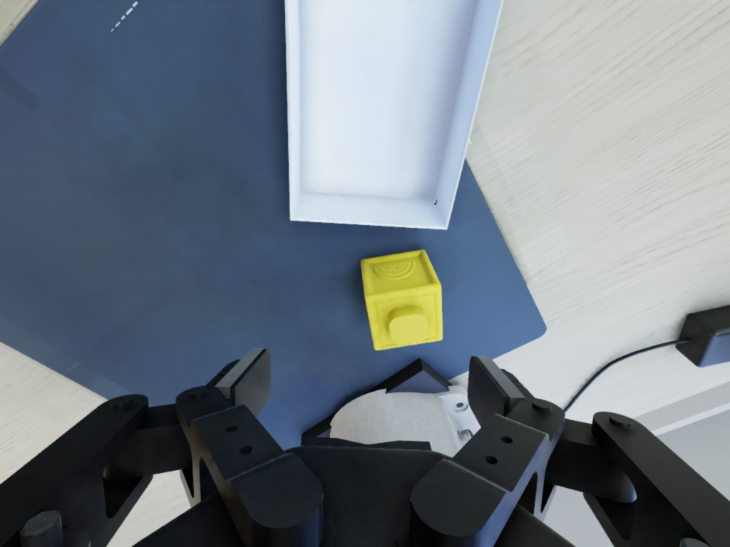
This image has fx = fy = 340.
Q: which one is more distant the spot at pixel (110, 478) or the yellow block at (405, 315)
A: the yellow block at (405, 315)
Q: Quick check: how far is the yellow block at (405, 315) from the spot at pixel (421, 44) (m)?
A: ~0.161 m
Q: The spot at pixel (594, 502) is how far from the spot at pixel (143, 333) (m)?
A: ~0.324 m
Q: Work out which of the spot at pixel (47, 110) and the spot at pixel (143, 333) is closer to the camera.
A: the spot at pixel (47, 110)
Q: Assess if the spot at pixel (421, 44) is at a larger distance from the camera than the spot at pixel (594, 502). Return a boolean.
A: true
Q: Which is further into the scene, the spot at pixel (125, 17) or the spot at pixel (563, 490)?
A: the spot at pixel (563, 490)
